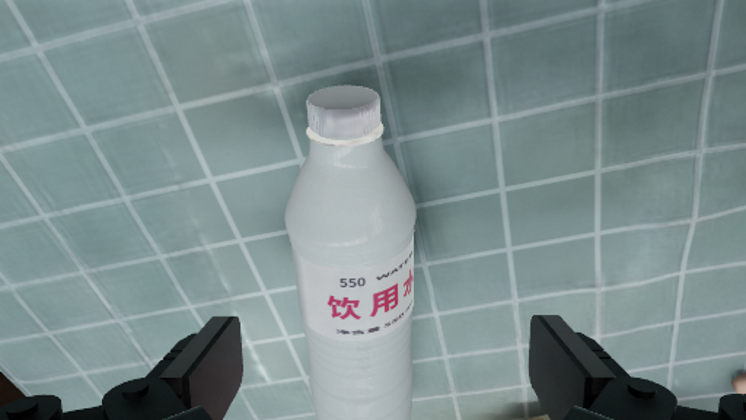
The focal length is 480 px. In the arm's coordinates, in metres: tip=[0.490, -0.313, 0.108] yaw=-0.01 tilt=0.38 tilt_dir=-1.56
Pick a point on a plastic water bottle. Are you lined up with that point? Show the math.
Plastic water bottle: pixel (356, 185)
Spot straight below the gripper: (382, 230)
Gap right in the picture: about -0.010 m
Gap up in the picture: about 0.018 m
Picture right, in the arm's axes = (cos(yaw), sin(yaw)) = (cos(-0.01), sin(-0.01)) = (1.000, -0.010)
Picture up, in the arm's axes = (-sin(yaw), cos(yaw)) = (0.010, 1.000)
Move = gap right * picture right + gap up * picture up = -0.010 * (1.000, -0.010) + 0.018 * (0.010, 1.000) = (-0.010, 0.018) m
New position = tip + move = (0.490, -0.313) + (-0.010, 0.018) = (0.480, -0.295) m
Distance to move = sqrt((-0.010)^2 + 0.018^2) = 0.021 m
Lined up (within 0.02 m)? 0.021 >= 0.02, so no
